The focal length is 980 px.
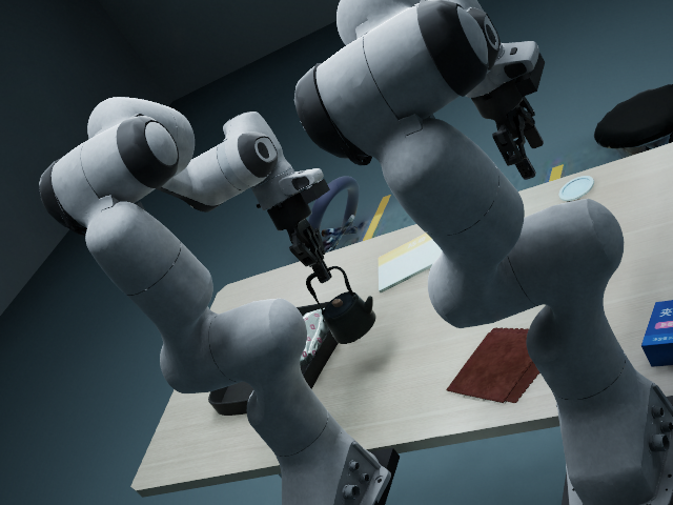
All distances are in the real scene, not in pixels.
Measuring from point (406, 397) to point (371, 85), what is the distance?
88.4 centimetres

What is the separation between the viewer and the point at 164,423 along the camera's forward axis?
221.1 centimetres

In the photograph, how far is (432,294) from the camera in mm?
1253

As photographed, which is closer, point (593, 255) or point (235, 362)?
point (593, 255)

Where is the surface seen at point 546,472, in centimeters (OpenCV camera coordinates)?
(57.6, 60.5, 268.8)

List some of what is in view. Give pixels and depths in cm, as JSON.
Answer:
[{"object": "dark arched tube", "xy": [350, 183], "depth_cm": 379.2}, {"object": "black teapot", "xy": [346, 323], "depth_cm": 185.6}, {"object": "light blue round disc", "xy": [578, 189], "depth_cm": 199.8}, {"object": "brown folded cloth", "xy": [517, 392], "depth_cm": 161.4}]

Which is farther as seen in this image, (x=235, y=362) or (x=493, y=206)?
(x=235, y=362)

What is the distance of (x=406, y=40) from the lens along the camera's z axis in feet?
3.29

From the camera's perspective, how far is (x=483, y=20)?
4.560 ft

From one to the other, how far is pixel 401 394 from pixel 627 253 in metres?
0.48

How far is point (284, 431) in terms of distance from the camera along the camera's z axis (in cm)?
152.9

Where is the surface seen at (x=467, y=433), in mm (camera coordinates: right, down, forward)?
(216, 300, 1618)

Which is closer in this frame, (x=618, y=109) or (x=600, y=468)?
(x=600, y=468)

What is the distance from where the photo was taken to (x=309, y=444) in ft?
5.08

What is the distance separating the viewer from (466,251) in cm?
111.2

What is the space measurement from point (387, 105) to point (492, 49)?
0.43 meters

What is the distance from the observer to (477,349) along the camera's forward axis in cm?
176.1

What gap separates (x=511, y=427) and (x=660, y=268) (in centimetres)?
38.0
